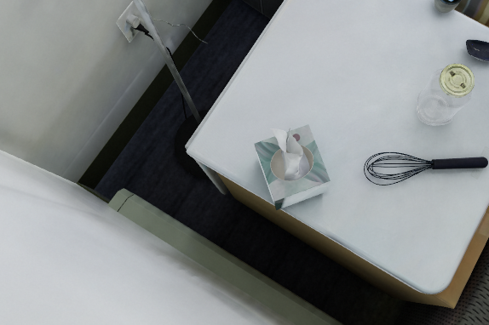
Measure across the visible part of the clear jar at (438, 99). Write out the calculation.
True span ≈ 8.0 cm
Opposite edges: (424, 88), (455, 113)
Span in the image = sqrt((455 - 424)^2 + (113 - 88)^2) = 40 px
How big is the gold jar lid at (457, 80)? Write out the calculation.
True span ≈ 6.7 cm
Opposite edges: (438, 80), (474, 80)
Span in the image = 474 - 438 = 36 px
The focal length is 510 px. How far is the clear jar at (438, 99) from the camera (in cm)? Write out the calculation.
Distance from the camera = focal length * true span / span in the image = 510 * 8.0 / 40 = 102.0 cm
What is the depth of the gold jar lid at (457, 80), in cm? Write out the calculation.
Distance from the camera = focal length * true span / span in the image = 510 * 6.7 / 36 = 94.9 cm
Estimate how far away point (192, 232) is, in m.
1.516
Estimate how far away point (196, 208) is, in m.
1.728
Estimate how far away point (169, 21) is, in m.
1.581
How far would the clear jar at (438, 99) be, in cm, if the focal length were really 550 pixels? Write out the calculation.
Distance from the camera = focal length * true span / span in the image = 550 * 8.0 / 40 = 110.0 cm
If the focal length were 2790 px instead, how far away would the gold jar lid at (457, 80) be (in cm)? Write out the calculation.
Distance from the camera = focal length * true span / span in the image = 2790 * 6.7 / 36 = 519.2 cm
